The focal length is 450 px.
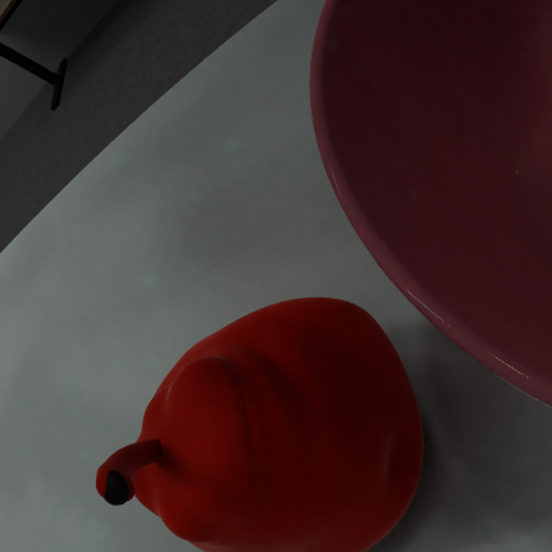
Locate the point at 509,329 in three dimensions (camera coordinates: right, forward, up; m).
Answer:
(0.052, 0.089, -0.011)

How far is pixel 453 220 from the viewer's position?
117 millimetres

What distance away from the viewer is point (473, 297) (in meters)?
0.094

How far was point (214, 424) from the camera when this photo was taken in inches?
3.04

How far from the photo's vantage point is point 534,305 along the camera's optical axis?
0.105 metres

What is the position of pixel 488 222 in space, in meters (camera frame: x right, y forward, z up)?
(0.063, 0.122, 0.015)

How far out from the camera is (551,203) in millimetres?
120

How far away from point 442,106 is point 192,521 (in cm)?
12.8

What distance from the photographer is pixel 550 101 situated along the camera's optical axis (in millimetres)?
126

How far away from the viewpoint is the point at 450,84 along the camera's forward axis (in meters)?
0.126

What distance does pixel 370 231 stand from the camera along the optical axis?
0.245ft

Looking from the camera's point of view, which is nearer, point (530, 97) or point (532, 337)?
point (532, 337)

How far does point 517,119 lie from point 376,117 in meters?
0.059

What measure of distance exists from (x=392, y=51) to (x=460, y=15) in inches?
1.26

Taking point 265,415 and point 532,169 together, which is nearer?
point 265,415

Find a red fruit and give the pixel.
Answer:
(263,480)

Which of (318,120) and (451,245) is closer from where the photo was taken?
(318,120)

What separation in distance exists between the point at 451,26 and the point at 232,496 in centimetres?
13.9
